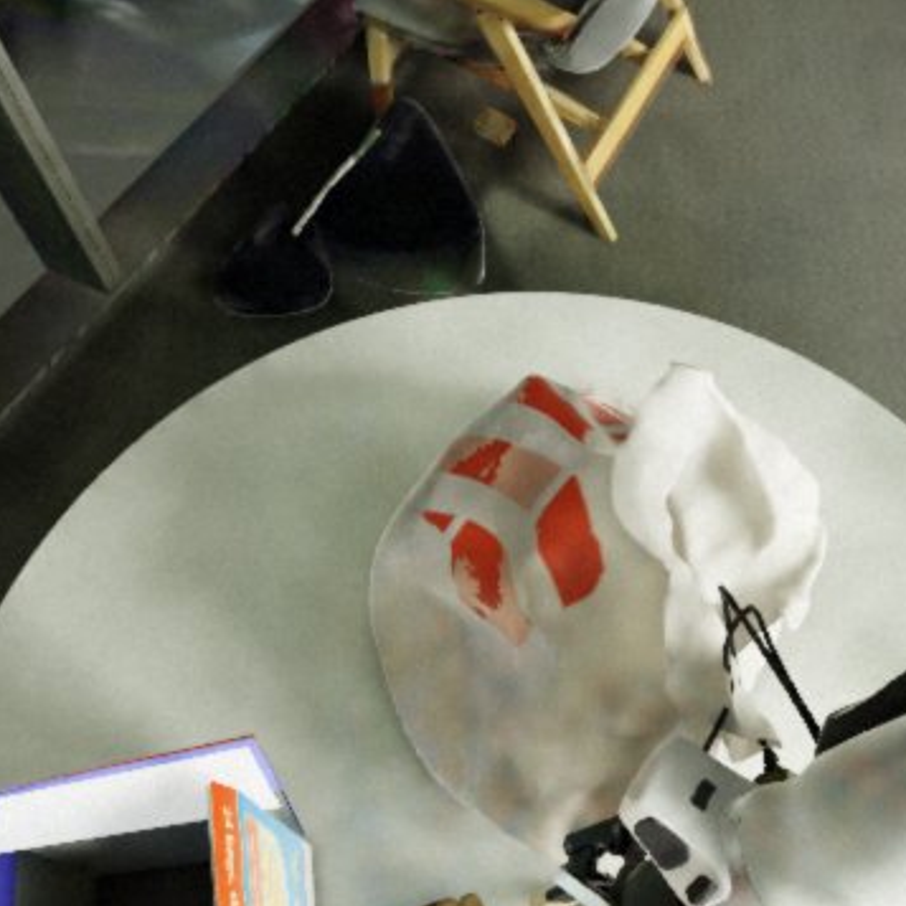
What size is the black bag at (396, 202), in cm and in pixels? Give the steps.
True span ≈ 38.8 cm
Opposite edges: (345, 161), (484, 273)
Apparent span = √((484 - 345)² + (273 - 161)²) = 179 px
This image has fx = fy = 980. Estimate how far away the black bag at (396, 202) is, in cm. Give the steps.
Depth = focal length · true span / apparent span = 980 · 38.8 / 179 = 212.4 cm
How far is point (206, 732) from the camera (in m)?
0.751
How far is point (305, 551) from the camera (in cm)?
82.8
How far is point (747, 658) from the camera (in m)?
0.762
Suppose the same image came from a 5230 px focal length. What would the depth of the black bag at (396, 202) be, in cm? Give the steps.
Depth = focal length · true span / apparent span = 5230 · 38.8 / 179 = 1133.7 cm
